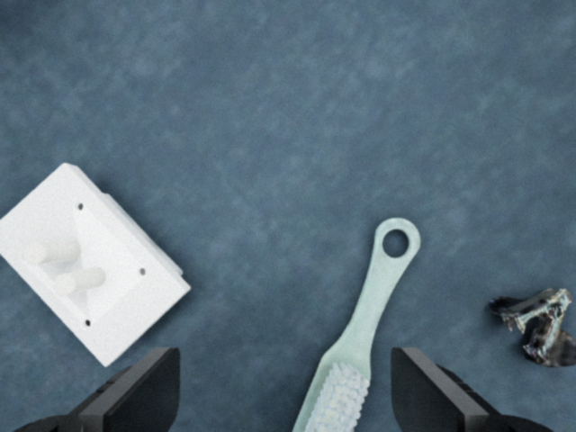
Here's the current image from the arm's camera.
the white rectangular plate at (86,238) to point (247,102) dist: 12.8 cm.
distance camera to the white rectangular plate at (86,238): 16.5 cm.
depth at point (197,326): 19.8 cm.
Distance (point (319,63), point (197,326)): 19.4 cm.
